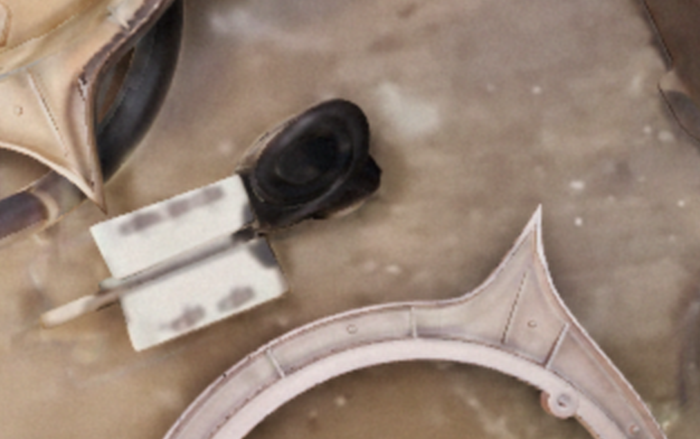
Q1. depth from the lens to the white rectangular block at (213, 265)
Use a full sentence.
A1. The distance from the camera to the white rectangular block at (213, 265) is 28.6 centimetres.

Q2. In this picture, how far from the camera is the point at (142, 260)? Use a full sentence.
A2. The picture puts the point at (142, 260) at a depth of 28.5 centimetres.

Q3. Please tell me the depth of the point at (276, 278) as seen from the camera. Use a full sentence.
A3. From where the picture was taken, the point at (276, 278) is about 28.7 centimetres away.

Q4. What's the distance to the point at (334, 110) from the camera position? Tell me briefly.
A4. The depth of the point at (334, 110) is 30.8 centimetres.

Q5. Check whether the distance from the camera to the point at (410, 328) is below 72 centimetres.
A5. Yes

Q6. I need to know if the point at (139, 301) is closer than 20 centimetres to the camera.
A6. No

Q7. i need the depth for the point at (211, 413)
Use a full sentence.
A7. The z-distance from the camera to the point at (211, 413) is 29.7 centimetres.

